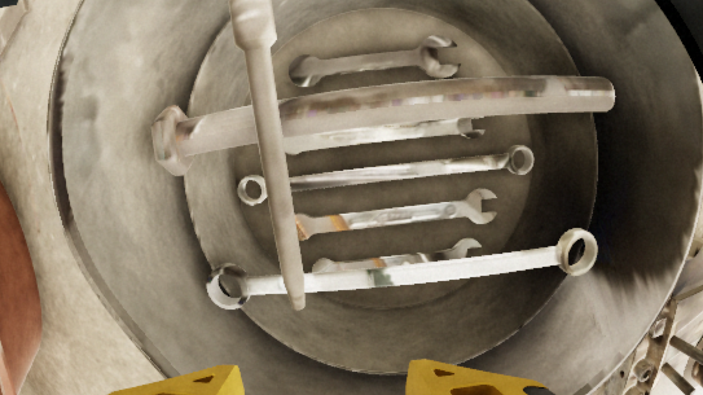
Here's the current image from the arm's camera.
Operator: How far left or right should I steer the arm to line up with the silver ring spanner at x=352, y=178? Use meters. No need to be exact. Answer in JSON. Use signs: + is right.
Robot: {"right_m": 0.02}
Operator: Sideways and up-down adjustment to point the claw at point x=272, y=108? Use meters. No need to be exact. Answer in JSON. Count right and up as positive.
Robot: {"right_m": -0.03, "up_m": 0.07}
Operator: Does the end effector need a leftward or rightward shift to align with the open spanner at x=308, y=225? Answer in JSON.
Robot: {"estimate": "left"}
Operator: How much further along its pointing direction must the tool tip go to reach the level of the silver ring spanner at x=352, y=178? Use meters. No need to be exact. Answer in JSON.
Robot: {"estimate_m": 0.18}
